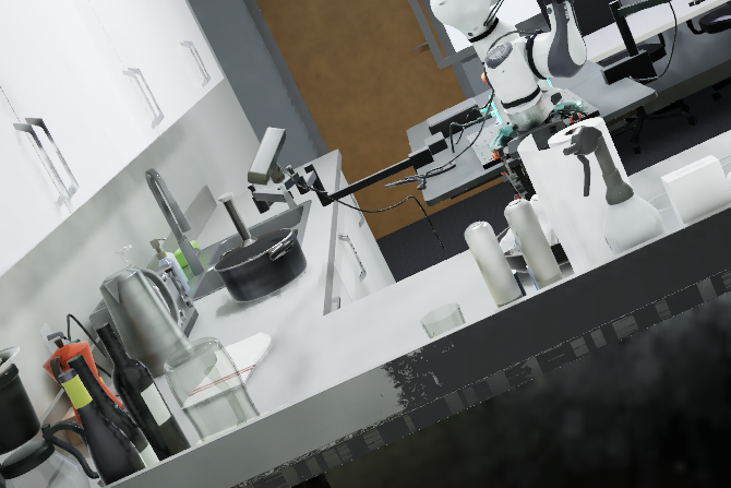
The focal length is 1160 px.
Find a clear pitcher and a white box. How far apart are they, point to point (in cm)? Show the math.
Clear pitcher: pixel (227, 399), depth ≈ 205.8 cm
White box: pixel (696, 189), depth ≈ 191.6 cm
Gap in the image plane ≈ 88.0 cm
Depth gap = 205.8 - 191.6 = 14.2 cm
Straight-line distance = √(gap in the image plane² + depth gap²) = √(88.0² + 14.2²) = 89.1 cm
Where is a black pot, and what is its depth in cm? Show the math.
Pixel: (263, 274)
Edges: (228, 291), (303, 251)
Apparent span = √((303 - 228)² + (291 - 251)²) = 85 px
True span ≈ 23.6 cm
Distance = focal length × true span / apparent span = 1160 × 23.6 / 85 = 322.1 cm
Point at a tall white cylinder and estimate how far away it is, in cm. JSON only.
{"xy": [496, 282], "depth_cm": 200.1}
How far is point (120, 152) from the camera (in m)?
2.957
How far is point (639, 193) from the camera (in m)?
2.534
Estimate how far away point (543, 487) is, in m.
2.182
